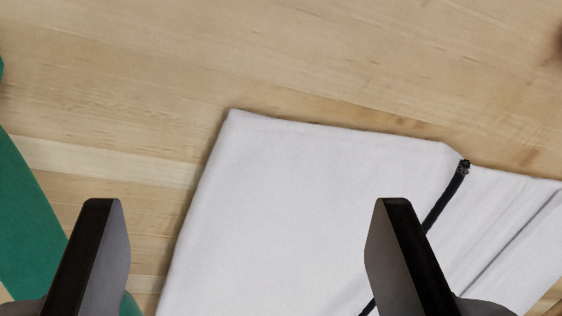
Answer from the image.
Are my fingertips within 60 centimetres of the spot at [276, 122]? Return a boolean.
True
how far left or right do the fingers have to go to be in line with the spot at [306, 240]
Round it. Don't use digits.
Right six centimetres.
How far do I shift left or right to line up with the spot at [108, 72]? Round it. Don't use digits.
Left eight centimetres.
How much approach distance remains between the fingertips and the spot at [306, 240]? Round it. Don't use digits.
Twenty-one centimetres.
